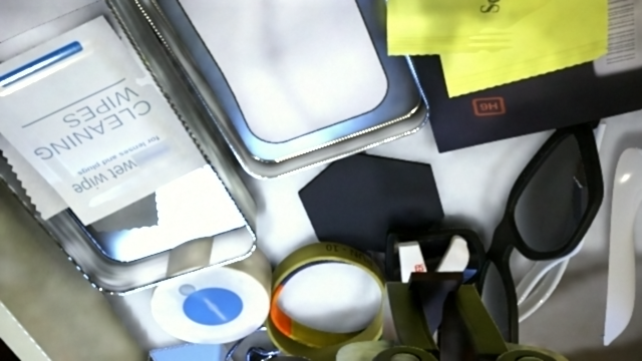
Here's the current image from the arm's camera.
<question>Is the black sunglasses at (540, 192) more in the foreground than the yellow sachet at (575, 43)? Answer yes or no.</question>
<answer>no</answer>
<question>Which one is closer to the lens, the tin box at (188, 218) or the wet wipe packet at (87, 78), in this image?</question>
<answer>wet wipe packet</answer>
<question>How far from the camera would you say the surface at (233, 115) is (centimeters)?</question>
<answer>29.6</answer>
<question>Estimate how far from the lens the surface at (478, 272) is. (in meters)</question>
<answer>0.358</answer>
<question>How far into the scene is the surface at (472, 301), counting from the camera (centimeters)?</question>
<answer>15.7</answer>
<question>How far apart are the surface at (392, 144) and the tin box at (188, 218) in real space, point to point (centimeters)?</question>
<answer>9.9</answer>
